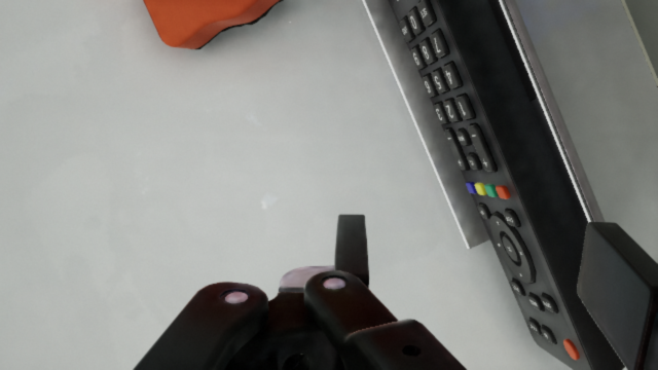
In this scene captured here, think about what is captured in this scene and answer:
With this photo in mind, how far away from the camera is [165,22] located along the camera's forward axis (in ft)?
0.72

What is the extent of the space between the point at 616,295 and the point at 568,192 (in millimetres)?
66

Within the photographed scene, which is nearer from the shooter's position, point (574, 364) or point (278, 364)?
point (278, 364)

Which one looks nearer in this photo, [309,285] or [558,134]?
[309,285]

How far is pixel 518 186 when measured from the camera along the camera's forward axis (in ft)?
0.66

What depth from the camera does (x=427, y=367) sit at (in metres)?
0.09

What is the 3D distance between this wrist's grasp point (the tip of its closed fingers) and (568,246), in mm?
51

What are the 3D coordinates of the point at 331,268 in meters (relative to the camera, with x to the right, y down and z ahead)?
(0.001, 0.019, 0.140)

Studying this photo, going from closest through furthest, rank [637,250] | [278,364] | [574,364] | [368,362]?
[368,362] < [278,364] < [637,250] < [574,364]

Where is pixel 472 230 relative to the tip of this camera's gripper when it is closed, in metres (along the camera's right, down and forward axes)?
(0.019, 0.002, 0.081)

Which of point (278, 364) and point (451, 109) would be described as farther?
point (451, 109)

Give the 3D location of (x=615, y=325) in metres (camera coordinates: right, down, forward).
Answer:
(0.066, 0.032, 0.145)

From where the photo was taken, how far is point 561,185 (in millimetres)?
205

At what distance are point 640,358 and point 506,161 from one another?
81 mm

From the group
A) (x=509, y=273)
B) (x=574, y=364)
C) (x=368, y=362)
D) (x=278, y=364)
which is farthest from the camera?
(x=509, y=273)

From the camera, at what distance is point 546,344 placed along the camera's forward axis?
0.795ft

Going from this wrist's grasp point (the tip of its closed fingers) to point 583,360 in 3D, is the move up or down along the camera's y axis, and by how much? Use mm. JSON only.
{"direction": "down", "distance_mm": 42}

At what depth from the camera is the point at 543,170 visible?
20.3cm

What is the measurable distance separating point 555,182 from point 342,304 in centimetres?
11.7

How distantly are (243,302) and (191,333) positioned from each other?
0.01m

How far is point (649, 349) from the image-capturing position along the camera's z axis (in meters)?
0.13

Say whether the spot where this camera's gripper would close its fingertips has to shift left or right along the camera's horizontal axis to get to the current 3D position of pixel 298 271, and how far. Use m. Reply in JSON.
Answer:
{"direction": "left", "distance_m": 0.045}

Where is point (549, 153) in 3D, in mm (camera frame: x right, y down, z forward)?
(71, -10, 204)

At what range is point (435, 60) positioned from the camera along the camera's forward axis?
0.22m

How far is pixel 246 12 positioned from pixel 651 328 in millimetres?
157

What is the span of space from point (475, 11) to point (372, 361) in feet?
0.45

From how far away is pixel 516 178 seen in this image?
0.662 ft
